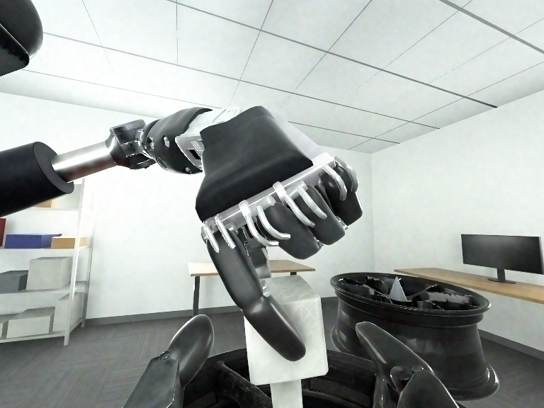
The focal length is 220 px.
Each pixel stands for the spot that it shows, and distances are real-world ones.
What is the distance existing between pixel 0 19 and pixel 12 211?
0.274 metres

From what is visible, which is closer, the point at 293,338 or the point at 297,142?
the point at 293,338

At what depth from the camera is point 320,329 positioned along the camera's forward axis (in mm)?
116

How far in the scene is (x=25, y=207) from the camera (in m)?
0.293

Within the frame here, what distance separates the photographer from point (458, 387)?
0.596 meters

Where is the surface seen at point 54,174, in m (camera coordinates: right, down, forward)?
(-0.341, -0.047, 0.301)

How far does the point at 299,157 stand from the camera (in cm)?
10.3

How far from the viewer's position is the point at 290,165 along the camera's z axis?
0.104m

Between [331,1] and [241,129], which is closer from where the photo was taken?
[241,129]

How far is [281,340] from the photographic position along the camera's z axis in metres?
0.095

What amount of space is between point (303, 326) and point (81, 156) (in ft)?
1.347

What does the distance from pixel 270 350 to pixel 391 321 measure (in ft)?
2.220

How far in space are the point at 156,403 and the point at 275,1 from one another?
6.425 feet

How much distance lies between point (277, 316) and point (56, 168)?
41.9 centimetres

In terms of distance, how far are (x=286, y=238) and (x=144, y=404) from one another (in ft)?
0.262

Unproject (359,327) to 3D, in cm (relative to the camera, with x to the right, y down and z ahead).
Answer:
(4.3, 6.3, 11.7)

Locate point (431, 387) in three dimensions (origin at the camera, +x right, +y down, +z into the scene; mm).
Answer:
(48, 57, 73)

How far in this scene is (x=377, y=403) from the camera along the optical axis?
27.6cm

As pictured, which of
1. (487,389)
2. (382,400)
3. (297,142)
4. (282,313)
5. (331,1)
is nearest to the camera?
(282,313)

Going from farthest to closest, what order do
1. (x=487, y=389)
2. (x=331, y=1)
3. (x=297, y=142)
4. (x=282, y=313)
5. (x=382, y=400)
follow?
(x=331, y=1) → (x=487, y=389) → (x=382, y=400) → (x=297, y=142) → (x=282, y=313)

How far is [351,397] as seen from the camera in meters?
0.339

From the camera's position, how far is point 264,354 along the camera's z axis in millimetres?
111

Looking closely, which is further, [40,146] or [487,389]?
[487,389]
